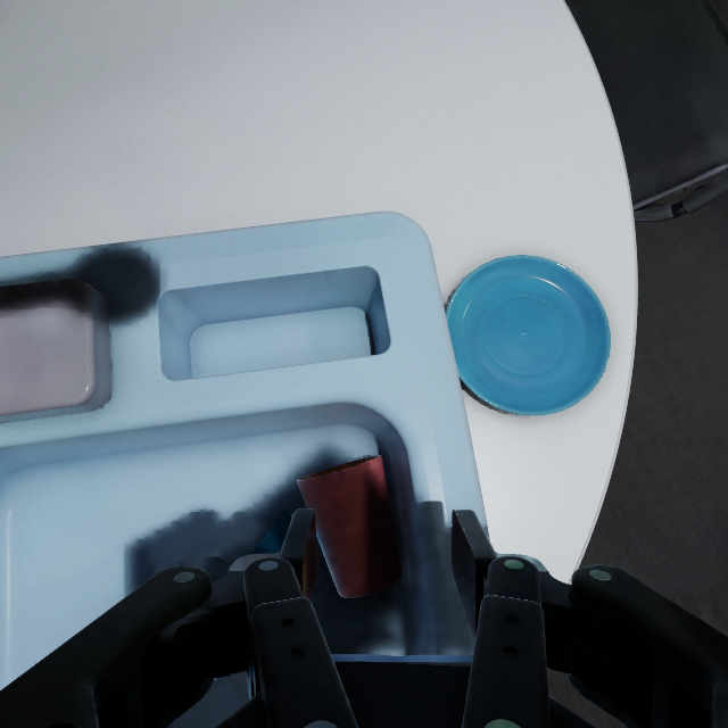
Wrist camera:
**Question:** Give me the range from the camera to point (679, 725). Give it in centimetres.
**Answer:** The depth is 9.7 cm.

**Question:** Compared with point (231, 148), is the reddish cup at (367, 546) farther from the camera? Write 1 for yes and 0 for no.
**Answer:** 0

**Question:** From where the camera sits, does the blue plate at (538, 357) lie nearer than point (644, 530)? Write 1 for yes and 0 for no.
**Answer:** 1

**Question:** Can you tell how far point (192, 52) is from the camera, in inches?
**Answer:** Roughly 13.9 in.

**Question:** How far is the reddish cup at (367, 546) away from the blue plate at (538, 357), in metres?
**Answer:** Around 0.160 m.

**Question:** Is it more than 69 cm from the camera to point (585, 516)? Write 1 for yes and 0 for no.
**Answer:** 0

